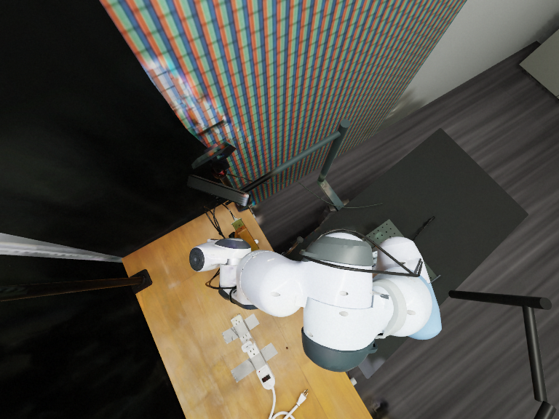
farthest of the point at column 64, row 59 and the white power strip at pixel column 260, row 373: white power strip at pixel column 260, row 373
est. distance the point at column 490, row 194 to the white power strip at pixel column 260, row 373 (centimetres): 130
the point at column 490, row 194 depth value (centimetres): 110
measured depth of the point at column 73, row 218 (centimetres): 67
